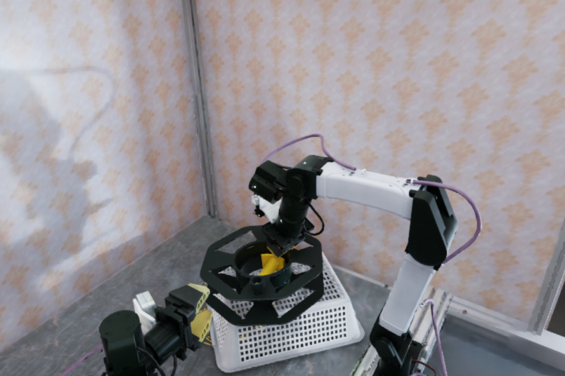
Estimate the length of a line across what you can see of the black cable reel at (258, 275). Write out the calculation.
True size ≈ 25.2 cm
Opposite edges: (200, 277), (323, 273)
Apparent size = √((323 - 200)² + (277 - 273)²) = 123 px
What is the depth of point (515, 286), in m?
1.048
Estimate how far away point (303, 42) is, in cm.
108.8
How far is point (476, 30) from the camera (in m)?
0.878
